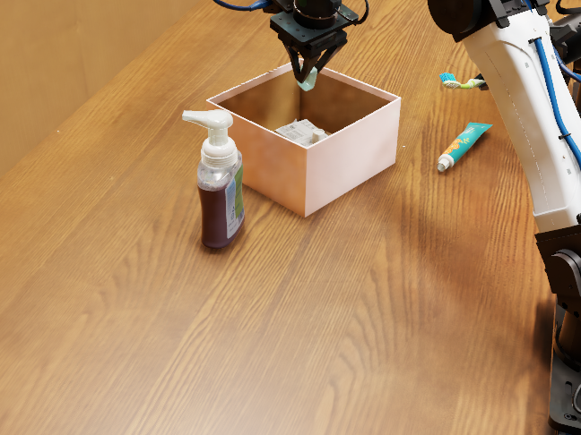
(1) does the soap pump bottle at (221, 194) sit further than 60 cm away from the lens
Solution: yes
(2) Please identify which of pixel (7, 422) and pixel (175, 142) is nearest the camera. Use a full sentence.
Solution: Checking pixel (7, 422) against pixel (175, 142), the one with less depth is pixel (7, 422).
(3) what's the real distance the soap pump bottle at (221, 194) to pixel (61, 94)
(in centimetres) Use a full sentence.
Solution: In the real scene, the soap pump bottle at (221, 194) and pixel (61, 94) are separated by 44.0 cm, point to point.
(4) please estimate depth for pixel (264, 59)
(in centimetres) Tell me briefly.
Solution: In camera coordinates, pixel (264, 59) has a depth of 141.6 cm.
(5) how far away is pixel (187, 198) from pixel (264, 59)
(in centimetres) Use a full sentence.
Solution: Taking depth into account, pixel (264, 59) and pixel (187, 198) are 44.5 cm apart.
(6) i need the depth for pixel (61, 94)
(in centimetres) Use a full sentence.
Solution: In this image, the depth of pixel (61, 94) is roughly 122.4 cm.
